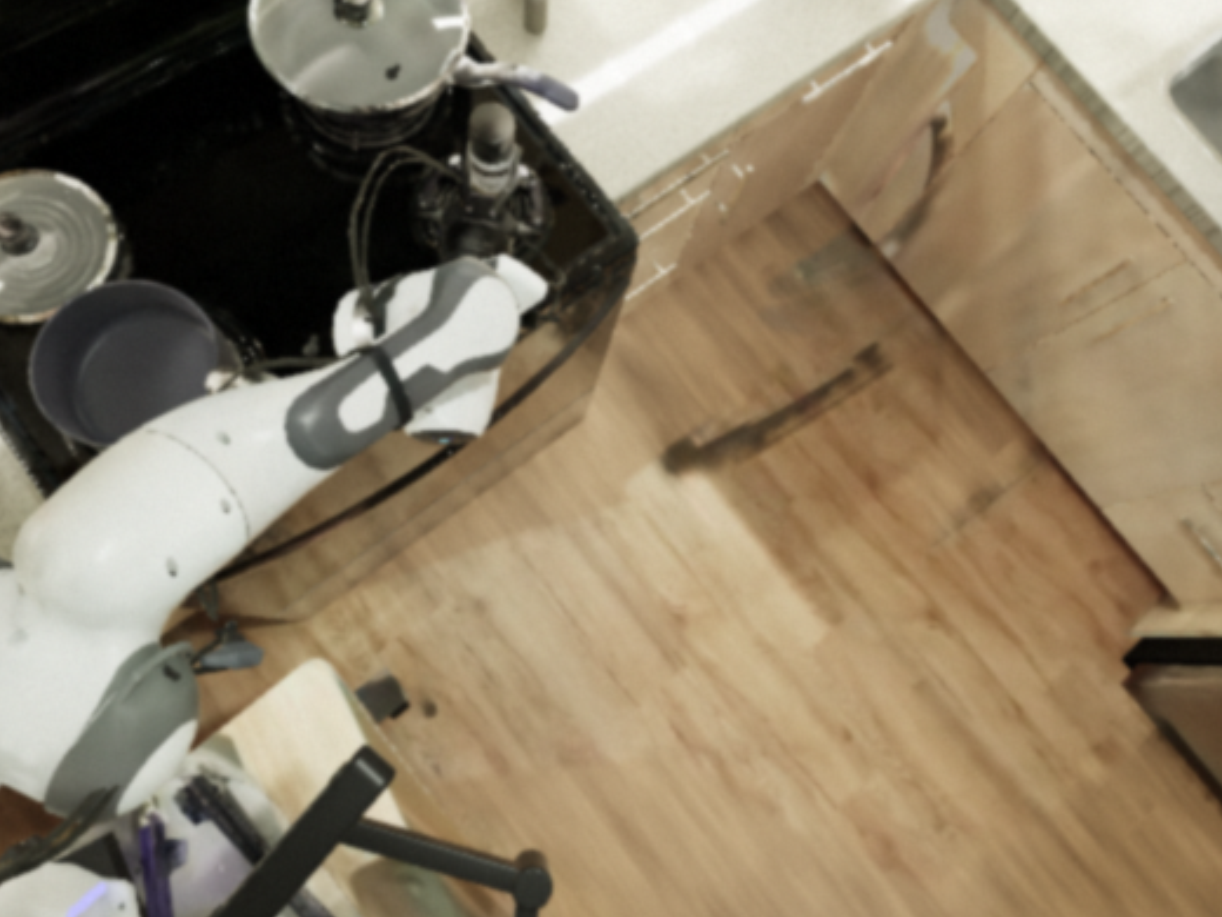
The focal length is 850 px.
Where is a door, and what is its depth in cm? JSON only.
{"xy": [1037, 245], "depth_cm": 167.5}
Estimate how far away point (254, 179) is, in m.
1.07
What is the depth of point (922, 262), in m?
1.98
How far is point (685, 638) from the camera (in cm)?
191.8
